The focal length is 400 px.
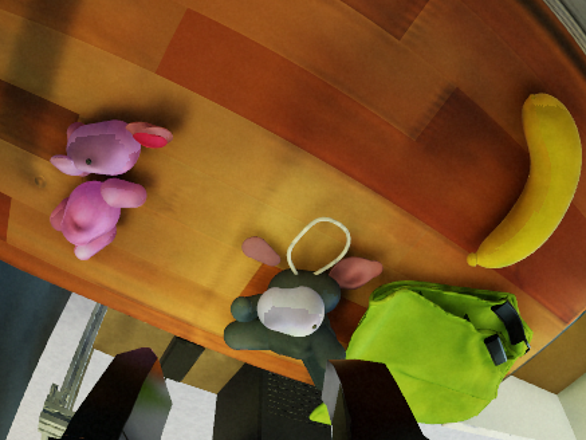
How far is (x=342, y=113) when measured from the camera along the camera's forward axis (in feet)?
0.508

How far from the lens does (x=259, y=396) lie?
0.653 metres

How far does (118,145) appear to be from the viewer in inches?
5.41

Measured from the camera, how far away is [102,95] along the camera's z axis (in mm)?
145

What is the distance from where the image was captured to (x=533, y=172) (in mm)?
157

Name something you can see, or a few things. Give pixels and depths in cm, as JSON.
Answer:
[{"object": "pink plush toy", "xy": [94, 156], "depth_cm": 13.6}, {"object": "yellow banana", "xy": [524, 217], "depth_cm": 16.3}, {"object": "grey mouse toy", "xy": [288, 323], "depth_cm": 17.1}, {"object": "green cloth", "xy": [404, 322], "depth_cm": 21.1}]

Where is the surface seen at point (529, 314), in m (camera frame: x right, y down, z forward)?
(0.156, 0.059, 0.225)

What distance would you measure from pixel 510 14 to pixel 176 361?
2.525ft

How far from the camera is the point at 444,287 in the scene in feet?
0.667

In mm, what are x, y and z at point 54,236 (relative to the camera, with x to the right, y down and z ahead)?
(-123, 6, 180)

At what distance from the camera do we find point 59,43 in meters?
0.131

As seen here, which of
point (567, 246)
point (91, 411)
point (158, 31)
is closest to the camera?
point (91, 411)

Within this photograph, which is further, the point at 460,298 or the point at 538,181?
the point at 460,298

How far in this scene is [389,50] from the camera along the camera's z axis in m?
0.141

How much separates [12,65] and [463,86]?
0.621 ft

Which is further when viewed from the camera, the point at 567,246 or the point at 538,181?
the point at 567,246

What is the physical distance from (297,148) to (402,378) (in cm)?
17.2

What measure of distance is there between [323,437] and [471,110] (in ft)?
2.175
